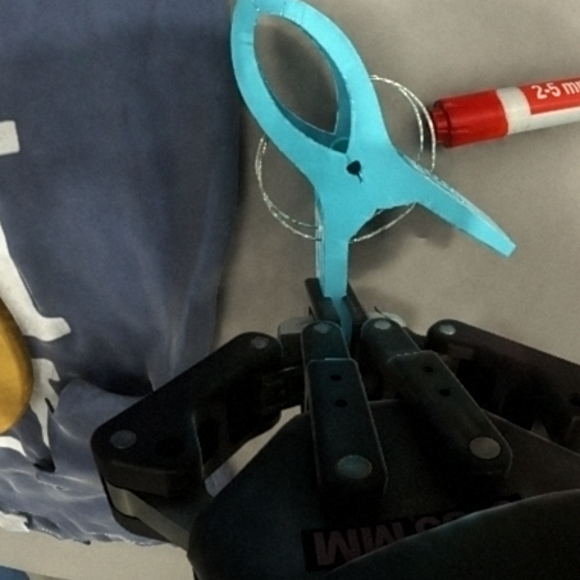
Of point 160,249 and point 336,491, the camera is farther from point 160,249.
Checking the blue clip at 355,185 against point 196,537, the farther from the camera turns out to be the blue clip at 355,185.
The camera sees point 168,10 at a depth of 12.7 cm.
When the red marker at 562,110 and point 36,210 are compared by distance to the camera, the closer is the red marker at 562,110.
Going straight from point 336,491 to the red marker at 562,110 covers 15.6 cm.
